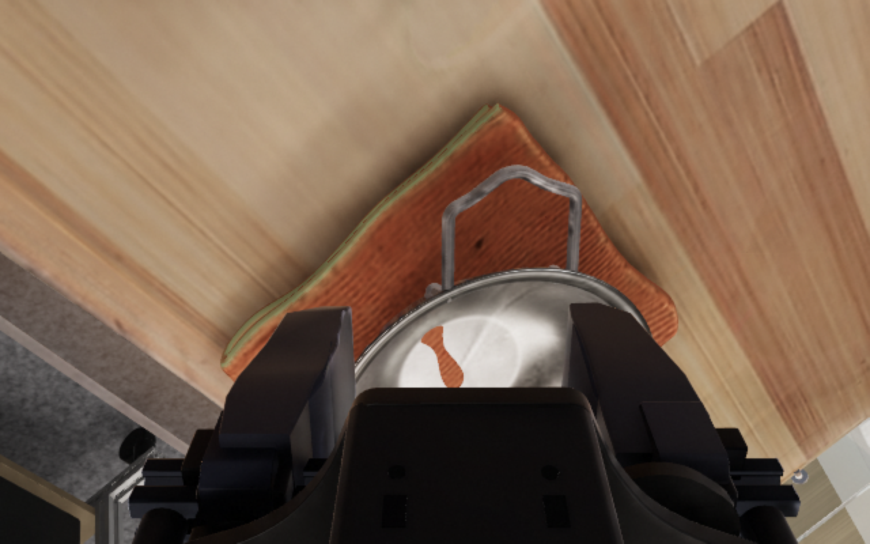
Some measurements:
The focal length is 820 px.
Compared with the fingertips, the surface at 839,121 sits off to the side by 5 inches right.
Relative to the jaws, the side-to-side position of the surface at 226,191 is 2 inches left.
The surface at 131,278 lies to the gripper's left.
